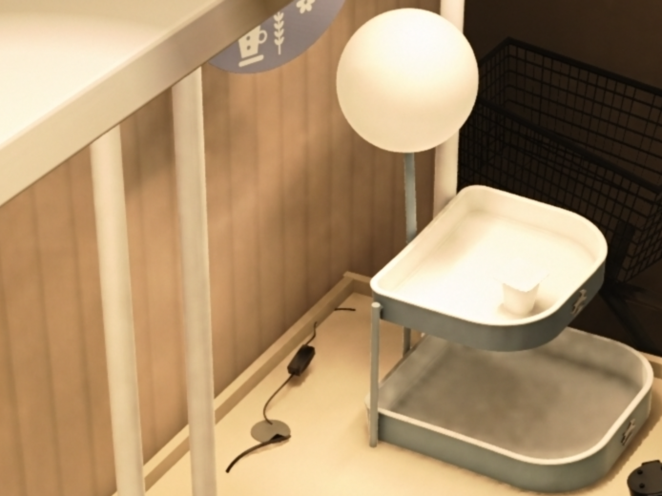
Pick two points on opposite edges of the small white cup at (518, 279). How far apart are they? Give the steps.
Real size ~ 7.6 cm
Endpoints: (504, 309), (528, 261)
Size in pixels = sqrt((528 - 504)**2 + (309 - 261)**2) = 54 px
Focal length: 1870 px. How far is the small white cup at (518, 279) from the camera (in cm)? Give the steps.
Distance = focal length * real size / size in pixels = 1870 * 7.6 / 54 = 263.2 cm
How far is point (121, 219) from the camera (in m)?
1.999
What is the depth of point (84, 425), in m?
2.478
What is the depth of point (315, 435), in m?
2.743
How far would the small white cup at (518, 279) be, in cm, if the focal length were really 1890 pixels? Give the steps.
Distance = focal length * real size / size in pixels = 1890 * 7.6 / 54 = 266.0 cm
